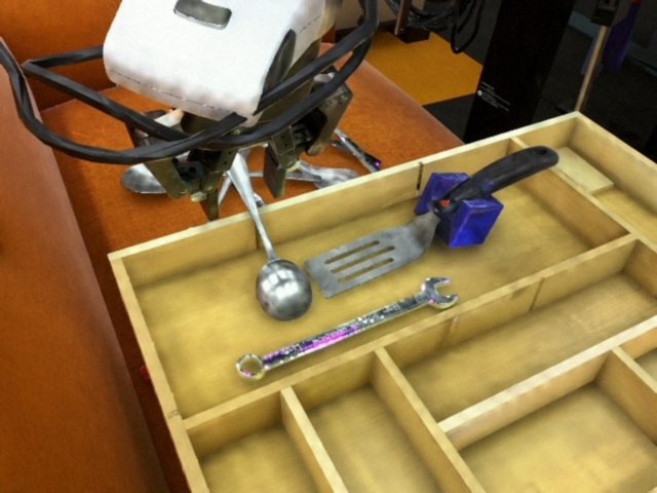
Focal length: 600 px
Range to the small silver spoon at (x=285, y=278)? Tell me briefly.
424 mm or so.
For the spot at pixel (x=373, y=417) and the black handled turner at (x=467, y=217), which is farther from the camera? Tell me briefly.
It would be the black handled turner at (x=467, y=217).
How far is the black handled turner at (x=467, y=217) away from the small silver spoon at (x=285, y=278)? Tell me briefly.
Around 144 mm.
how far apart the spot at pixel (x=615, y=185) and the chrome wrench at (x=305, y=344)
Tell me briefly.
They're about 336 mm apart.
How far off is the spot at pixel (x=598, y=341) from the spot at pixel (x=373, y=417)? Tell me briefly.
Looks like 173 mm.
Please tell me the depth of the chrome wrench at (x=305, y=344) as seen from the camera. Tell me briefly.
402 mm from the camera.
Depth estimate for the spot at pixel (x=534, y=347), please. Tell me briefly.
412 mm.
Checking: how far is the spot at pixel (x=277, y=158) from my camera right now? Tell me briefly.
Roughly 410 mm from the viewpoint.
